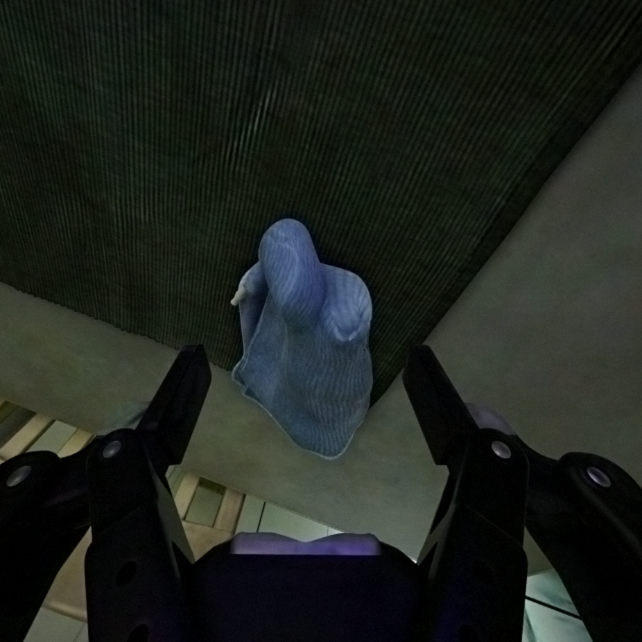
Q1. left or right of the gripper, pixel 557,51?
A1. The answer is right.

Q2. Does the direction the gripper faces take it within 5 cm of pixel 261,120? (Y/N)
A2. N

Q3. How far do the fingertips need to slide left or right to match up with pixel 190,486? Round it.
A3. 17 cm to the left, roughly.

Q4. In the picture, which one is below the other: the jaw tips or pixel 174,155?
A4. The jaw tips appear below pixel 174,155 in the picture.

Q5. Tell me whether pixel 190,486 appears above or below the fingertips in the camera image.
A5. Pixel 190,486 appears below the fingertips in the camera image.

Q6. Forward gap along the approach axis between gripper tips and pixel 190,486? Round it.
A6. Pixel 190,486: 8 cm.

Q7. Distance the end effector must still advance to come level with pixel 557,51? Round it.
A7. Pixel 557,51 is 4 cm ahead.

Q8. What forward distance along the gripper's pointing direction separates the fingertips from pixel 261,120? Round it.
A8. Approximately 6 cm.

